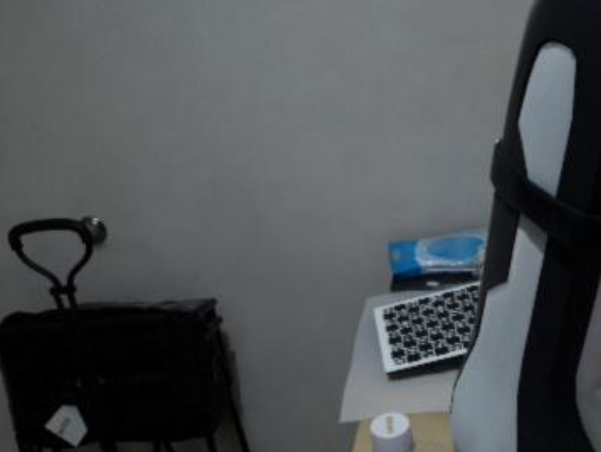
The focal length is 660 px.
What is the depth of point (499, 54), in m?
1.143
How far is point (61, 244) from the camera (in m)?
1.482
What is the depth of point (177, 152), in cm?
133.3
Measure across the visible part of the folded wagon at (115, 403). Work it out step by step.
True size: about 51.4 cm
Endpoints: (15, 432), (231, 372)
Size in pixels = sqrt((231 - 15)^2 + (432 - 372)^2) = 224 px
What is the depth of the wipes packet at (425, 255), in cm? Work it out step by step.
True size: about 15.7 cm
Endpoints: (389, 261), (476, 248)
Size in pixels = sqrt((476 - 389)^2 + (261 - 248)^2) = 88 px
Depth = focal length * true size / size in pixels = 660 * 15.7 / 88 = 117.8 cm
